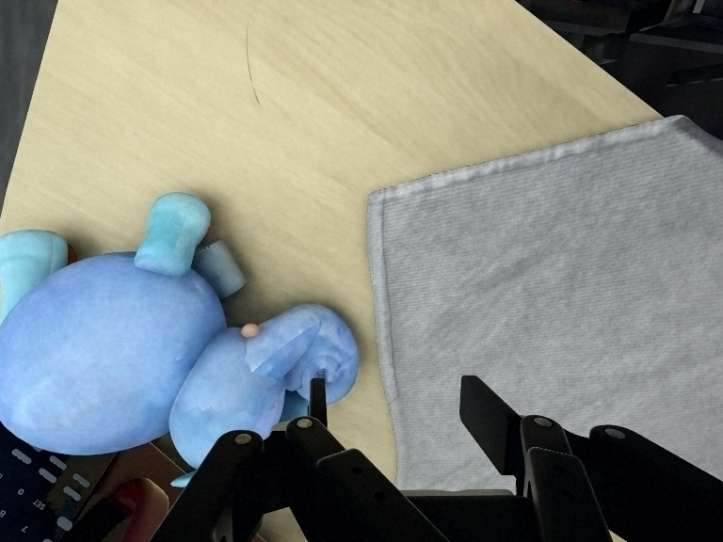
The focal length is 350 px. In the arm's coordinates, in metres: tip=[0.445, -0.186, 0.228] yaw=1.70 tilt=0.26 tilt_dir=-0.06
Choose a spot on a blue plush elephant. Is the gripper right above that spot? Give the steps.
Blue plush elephant: pixel (104, 364)
Going straight down, the gripper lands at: (365, 272)
Error right in the picture: about -0.156 m
Error up in the picture: about -0.012 m
Picture right, in the arm's axes = (cos(yaw), sin(yaw)) = (cos(1.70), sin(1.70)) = (-0.129, 0.992)
Picture up, in the arm's axes = (-sin(yaw), cos(yaw)) = (-0.992, -0.129)
Move = error right * picture right + error up * picture up = -0.156 * (-0.129, 0.992) + (-0.012) * (-0.992, -0.129) = (0.032, -0.153) m
New position = tip + move = (0.445, -0.186) + (0.032, -0.153) = (0.477, -0.339) m
Distance to move = sqrt(0.032^2 + (-0.153)^2) = 0.156 m
Lined up (within 0.02 m)? 0.156 >= 0.02, so no
